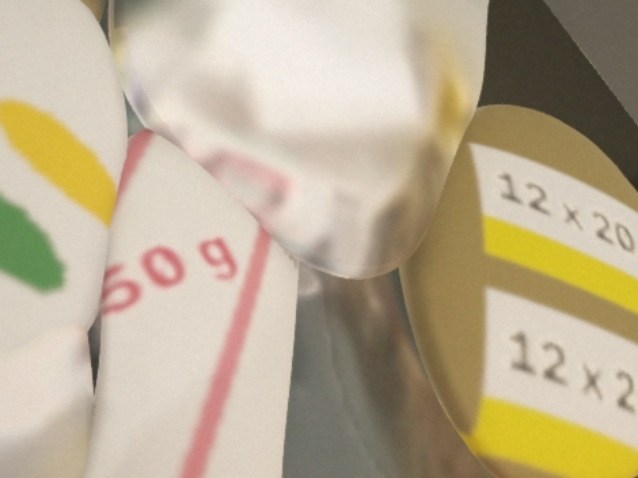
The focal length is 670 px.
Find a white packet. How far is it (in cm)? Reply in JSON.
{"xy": [202, 281], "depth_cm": 22.7}
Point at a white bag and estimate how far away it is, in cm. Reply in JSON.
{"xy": [259, 8], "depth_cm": 27.9}
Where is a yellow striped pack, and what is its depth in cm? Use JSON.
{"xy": [566, 303], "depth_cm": 29.9}
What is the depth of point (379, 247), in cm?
27.0
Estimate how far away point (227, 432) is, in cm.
20.7
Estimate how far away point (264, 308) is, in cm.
23.8
